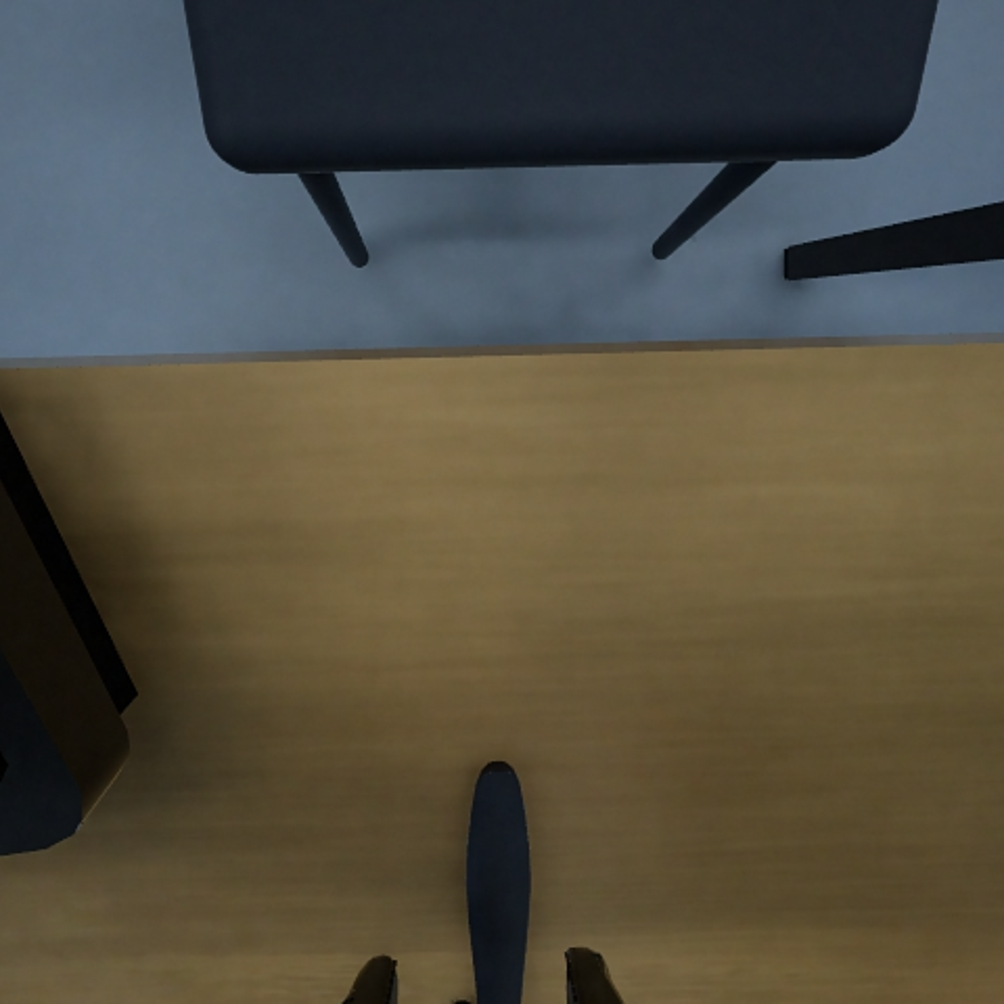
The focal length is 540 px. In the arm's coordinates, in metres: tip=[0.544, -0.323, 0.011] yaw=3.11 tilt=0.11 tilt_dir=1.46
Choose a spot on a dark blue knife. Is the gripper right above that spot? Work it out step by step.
Dark blue knife: at (492, 823)
Spot straight below the gripper: (480, 834)
Error right in the picture ~ 0.003 m
Error up in the picture ~ 0.003 m
Picture right, in the arm's axes = (cos(yaw), sin(yaw)) = (cos(3.11), sin(3.11)) = (-1.000, 0.032)
Picture up, in the arm's axes = (-sin(yaw), cos(yaw)) = (-0.032, -1.000)
Move = error right * picture right + error up * picture up = 0.003 * (-1.000, 0.032) + 0.003 * (-0.032, -1.000) = (-0.003, -0.003) m
New position = tip + move = (0.544, -0.323) + (-0.003, -0.003) = (0.541, -0.326) m
Distance to move = sqrt((-0.003)**2 + (-0.003)**2) = 0.004 m
Lined up (within 0.02 m)? 0.004 < 0.02, so yes
